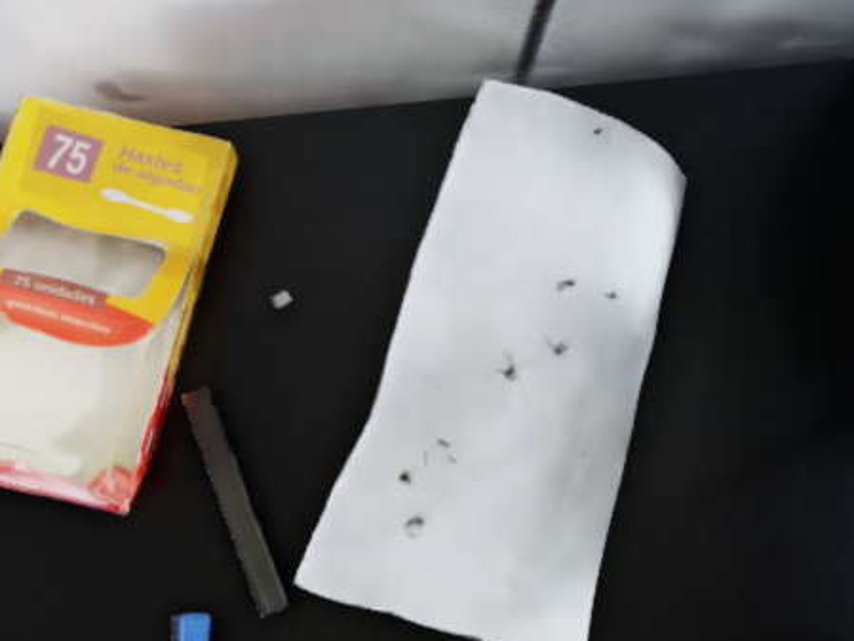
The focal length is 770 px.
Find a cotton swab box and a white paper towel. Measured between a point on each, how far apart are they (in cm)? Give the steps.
Cotton swab box: pixel (113, 196), depth ≈ 29.2 cm
White paper towel: pixel (550, 371), depth ≈ 27.4 cm
Gap in the image plane ≈ 17.4 cm
Depth gap = 29.2 - 27.4 = 1.8 cm
Distance = √(gap in the image plane² + depth gap²) = √(17.4² + 1.8²) = 17.5 cm
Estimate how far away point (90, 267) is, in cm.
30.4
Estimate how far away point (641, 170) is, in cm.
27.6
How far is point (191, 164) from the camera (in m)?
0.293
